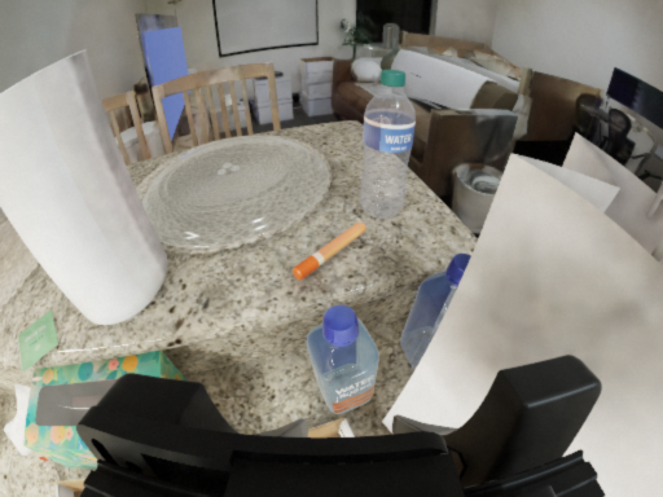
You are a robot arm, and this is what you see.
is the round plate at pixel (x=215, y=209) further away than 24 inches from cam
A) Yes
B) No
B)
Find which of the clear water bottle at pixel (x=393, y=121) and the white paper towel roll at pixel (x=60, y=176) lies farther from the camera.
A) the clear water bottle
B) the white paper towel roll
A)
Estimate how far from the lens the chair at pixel (x=237, y=71) is.
A) 70 inches
B) 129 inches
C) 38 inches
C)
I'd like the distance from the camera to the green flat packet at pixel (x=31, y=339).
A) 10 inches
B) 17 inches
C) 29 inches
A)
Give the depth of the point at (x=622, y=386) relative to the camera.
A) 1 inch
B) 3 inches
C) 2 inches
D) 6 inches
B)
how much behind the point at (x=110, y=255) is the point at (x=146, y=152)
A) 58 inches
B) 31 inches
C) 109 inches
B)
In terms of depth, which comes first from the camera: the point at (x=513, y=272) or the point at (x=266, y=399)?
A) the point at (x=513, y=272)
B) the point at (x=266, y=399)
A)
How far is the green flat packet at pixel (x=31, y=339) away from the chair at pixel (x=237, y=71)?
A) 199 inches
B) 435 inches
C) 91 inches
D) 42 inches
D)
